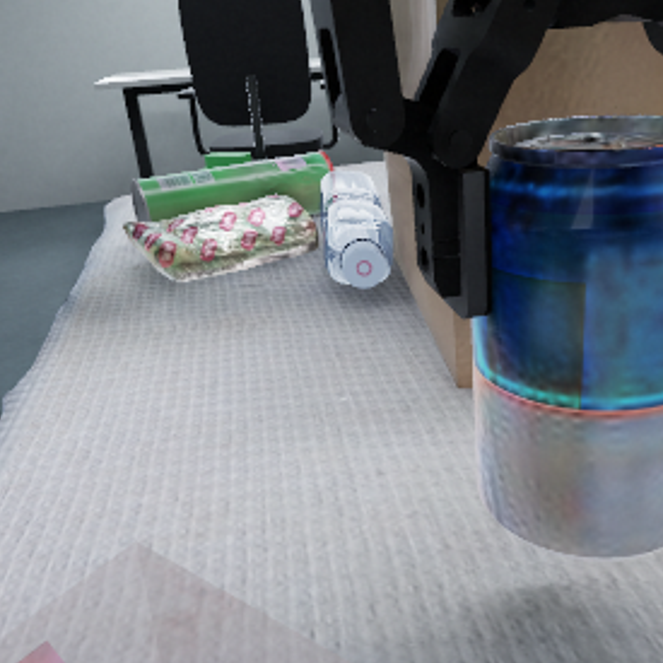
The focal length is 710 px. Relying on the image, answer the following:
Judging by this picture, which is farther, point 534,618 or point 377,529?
point 377,529

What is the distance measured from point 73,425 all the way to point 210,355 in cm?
9.9

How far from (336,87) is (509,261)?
0.057 meters

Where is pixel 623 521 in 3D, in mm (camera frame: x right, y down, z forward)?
(76, 49, 177)

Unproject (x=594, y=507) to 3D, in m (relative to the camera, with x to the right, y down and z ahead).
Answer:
(0.068, 0.045, 0.177)

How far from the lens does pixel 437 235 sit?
168 mm

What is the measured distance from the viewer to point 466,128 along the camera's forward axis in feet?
0.509

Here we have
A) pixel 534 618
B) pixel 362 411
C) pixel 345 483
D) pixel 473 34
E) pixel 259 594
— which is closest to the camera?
pixel 473 34

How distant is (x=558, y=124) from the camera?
0.195 meters

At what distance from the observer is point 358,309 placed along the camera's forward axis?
52.4 cm

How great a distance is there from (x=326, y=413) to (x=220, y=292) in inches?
9.00

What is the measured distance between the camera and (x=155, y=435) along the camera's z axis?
1.259 ft

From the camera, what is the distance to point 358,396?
0.400m

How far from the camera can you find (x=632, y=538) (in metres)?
0.179

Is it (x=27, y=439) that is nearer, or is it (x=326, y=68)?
(x=326, y=68)

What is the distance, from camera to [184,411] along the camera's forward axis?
40.5cm

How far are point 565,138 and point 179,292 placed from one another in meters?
0.453
